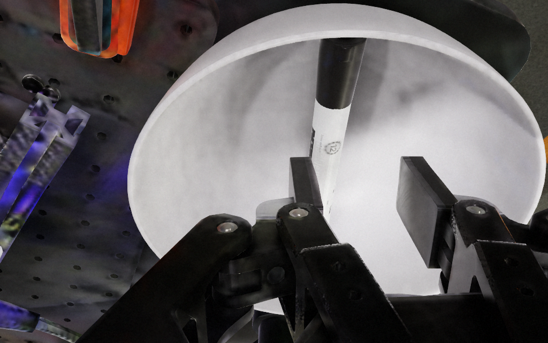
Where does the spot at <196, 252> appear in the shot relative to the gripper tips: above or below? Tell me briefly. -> In the shot, the spot at <196, 252> is below the gripper tips.
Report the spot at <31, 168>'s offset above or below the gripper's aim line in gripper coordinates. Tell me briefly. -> Shift 26 mm down.
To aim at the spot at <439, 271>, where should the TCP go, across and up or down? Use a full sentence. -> Aiming the tool tip at the spot at <439, 271> without moving forward requires 59 mm to the right and 77 mm down.
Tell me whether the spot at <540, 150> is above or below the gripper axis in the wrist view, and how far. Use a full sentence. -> In the gripper's frame, the spot at <540, 150> sits relative to its pointing line, up or down, at 6 mm up.
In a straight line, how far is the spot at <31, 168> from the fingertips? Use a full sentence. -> The straight-line distance between the gripper tips and the spot at <31, 168> is 167 mm.
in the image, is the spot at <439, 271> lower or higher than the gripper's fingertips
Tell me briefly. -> In the image, the spot at <439, 271> appears lower than the gripper's fingertips.
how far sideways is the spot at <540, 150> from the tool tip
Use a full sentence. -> Seen from the wrist camera, the spot at <540, 150> is offset from the fingertips by 71 mm to the right.
